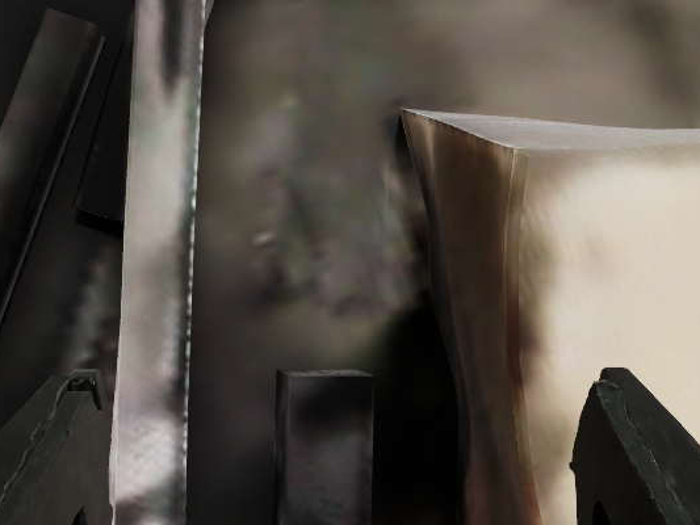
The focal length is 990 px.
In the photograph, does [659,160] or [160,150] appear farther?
[160,150]

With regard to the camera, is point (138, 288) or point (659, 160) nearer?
point (659, 160)

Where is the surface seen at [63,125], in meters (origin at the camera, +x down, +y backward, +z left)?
(-0.039, -0.285, 0.082)

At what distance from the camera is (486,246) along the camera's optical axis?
19.5 cm

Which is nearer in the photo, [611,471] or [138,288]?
[611,471]

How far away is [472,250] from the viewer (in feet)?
0.693

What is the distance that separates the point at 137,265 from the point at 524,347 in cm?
12.5

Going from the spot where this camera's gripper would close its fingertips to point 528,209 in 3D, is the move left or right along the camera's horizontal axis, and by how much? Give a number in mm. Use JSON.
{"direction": "right", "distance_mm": 32}

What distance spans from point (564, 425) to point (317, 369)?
143mm

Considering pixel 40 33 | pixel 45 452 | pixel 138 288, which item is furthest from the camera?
pixel 40 33

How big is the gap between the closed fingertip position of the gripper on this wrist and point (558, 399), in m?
0.074

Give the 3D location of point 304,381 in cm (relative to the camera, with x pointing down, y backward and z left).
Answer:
(3.4, -28.6, 1.3)

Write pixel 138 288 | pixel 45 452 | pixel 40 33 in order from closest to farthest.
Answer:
pixel 45 452, pixel 138 288, pixel 40 33

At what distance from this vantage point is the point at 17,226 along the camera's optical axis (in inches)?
10.92

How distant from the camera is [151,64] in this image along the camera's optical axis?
0.263 m

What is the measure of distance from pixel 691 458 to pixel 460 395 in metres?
0.197

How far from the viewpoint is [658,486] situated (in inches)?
3.32

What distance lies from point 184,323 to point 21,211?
59 millimetres

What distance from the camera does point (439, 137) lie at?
247mm

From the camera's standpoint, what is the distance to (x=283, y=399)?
0.972ft

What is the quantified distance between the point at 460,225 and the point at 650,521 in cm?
14.2

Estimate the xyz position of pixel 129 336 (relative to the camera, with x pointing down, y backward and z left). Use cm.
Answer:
(1.9, -26.1, 5.8)

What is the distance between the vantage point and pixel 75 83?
0.929ft

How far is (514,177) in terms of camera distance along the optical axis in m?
0.175

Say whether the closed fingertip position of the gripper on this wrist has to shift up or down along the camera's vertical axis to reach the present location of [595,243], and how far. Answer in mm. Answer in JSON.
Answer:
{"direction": "up", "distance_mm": 20}

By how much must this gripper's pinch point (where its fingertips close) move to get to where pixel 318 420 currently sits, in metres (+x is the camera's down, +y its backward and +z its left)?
(0.029, -0.177, 0.008)
